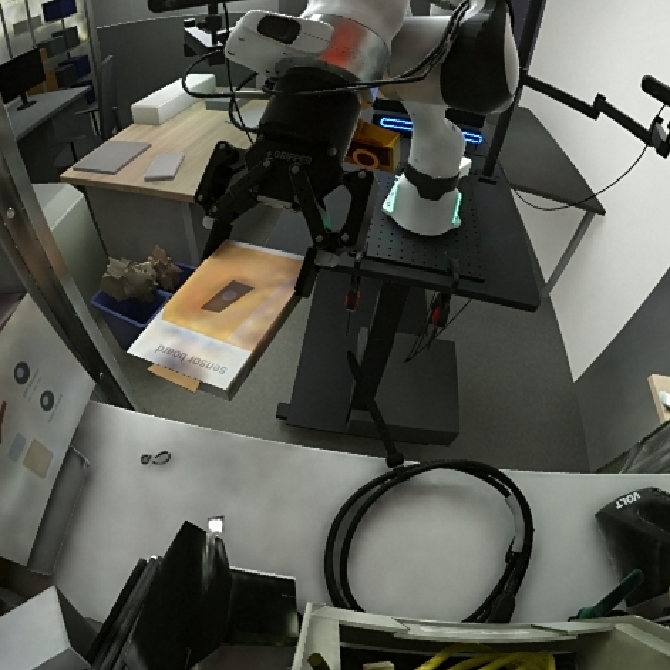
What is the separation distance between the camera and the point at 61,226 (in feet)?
4.770

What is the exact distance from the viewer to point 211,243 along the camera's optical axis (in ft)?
1.014

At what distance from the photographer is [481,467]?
0.912ft

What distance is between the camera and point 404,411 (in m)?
1.543

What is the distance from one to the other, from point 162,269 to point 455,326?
1531 mm

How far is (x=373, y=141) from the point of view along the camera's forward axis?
341 millimetres

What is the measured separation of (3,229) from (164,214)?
5.679 ft

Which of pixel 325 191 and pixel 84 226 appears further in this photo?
pixel 84 226

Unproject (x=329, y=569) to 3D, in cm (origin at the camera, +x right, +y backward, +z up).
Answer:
(-0.2, -24.2, -15.9)

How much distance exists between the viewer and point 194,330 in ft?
0.878

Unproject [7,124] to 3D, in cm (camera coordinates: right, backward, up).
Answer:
(-18.1, -15.0, 11.9)

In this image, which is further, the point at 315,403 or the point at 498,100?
the point at 315,403

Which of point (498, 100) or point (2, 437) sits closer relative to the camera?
point (2, 437)

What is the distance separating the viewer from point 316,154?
0.928ft

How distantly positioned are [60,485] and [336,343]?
167.1 cm

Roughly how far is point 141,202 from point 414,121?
4.870ft

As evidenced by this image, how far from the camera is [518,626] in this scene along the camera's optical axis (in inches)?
7.69
